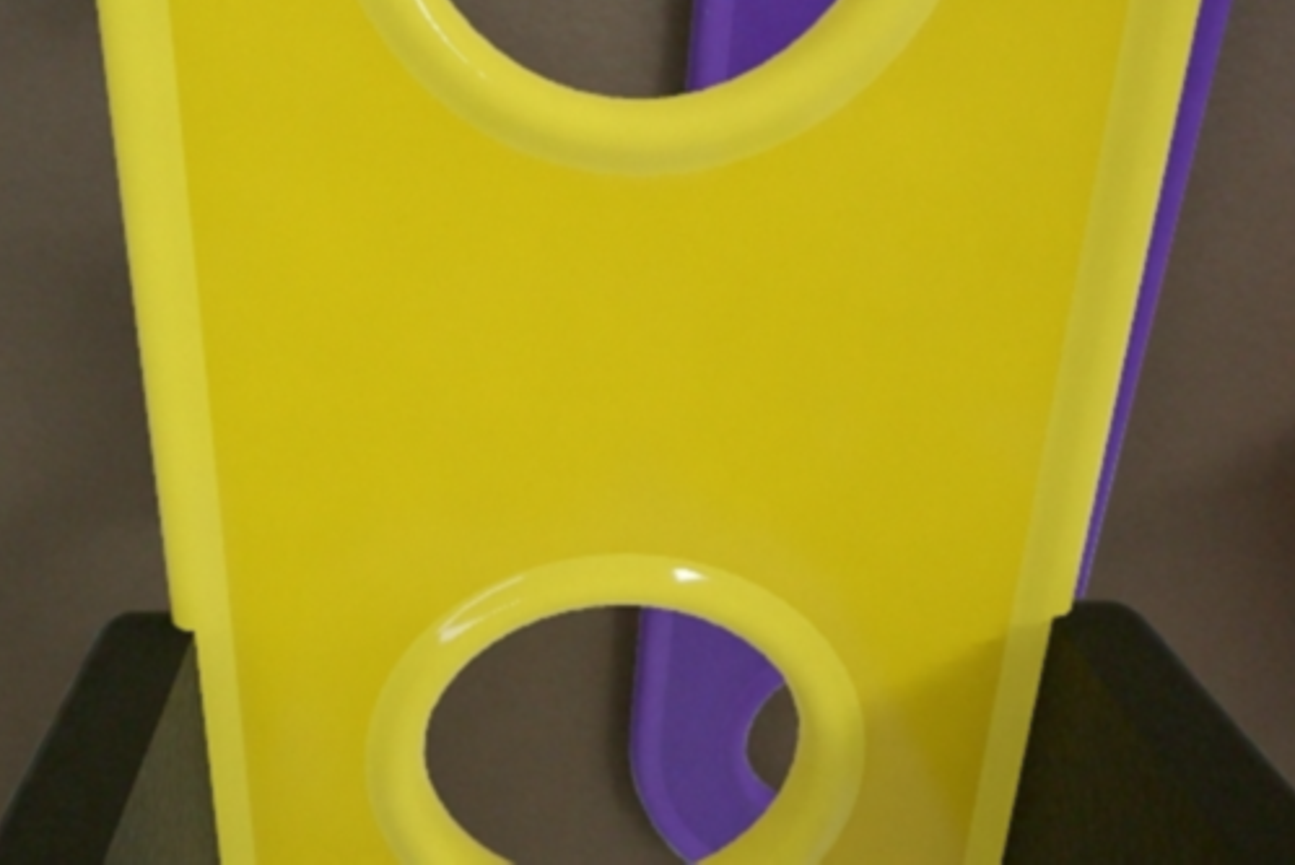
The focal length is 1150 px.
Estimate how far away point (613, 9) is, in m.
0.113
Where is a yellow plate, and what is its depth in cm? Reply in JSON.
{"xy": [442, 411], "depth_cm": 6.2}
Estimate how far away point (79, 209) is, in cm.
11.8
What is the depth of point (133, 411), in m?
0.127
